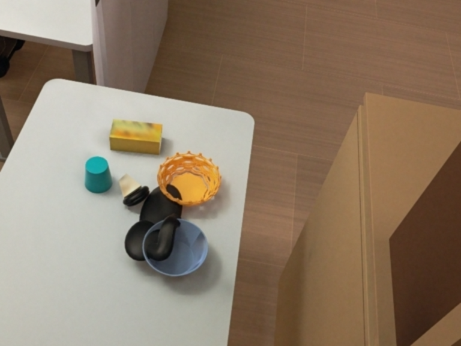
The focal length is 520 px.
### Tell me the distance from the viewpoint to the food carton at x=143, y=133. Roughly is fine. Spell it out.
One hundred thirty-three centimetres

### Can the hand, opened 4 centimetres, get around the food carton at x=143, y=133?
No

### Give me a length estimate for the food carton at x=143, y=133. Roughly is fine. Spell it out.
Thirteen centimetres

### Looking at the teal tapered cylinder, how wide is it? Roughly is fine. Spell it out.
Six centimetres

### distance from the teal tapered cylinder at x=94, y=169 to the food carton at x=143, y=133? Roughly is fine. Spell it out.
Seventeen centimetres

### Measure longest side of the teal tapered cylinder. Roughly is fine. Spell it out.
Nine centimetres

